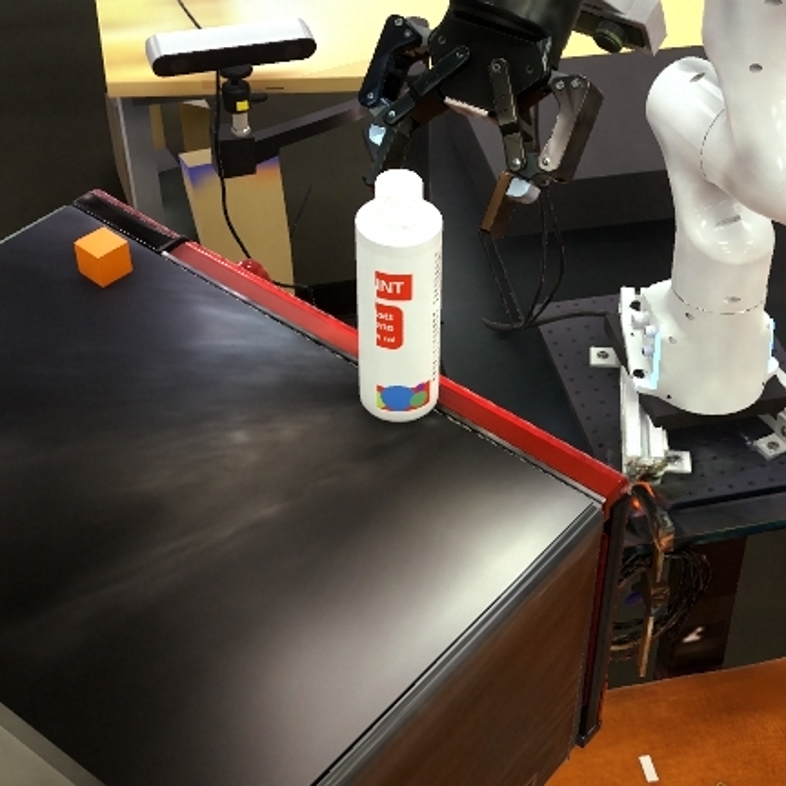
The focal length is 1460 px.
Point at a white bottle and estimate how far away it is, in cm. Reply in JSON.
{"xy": [393, 308], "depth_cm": 84.7}
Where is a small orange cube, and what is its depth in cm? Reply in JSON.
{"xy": [113, 257], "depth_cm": 98.7}
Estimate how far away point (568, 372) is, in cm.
187.5
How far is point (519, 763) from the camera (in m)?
0.96
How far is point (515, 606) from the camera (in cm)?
81.9
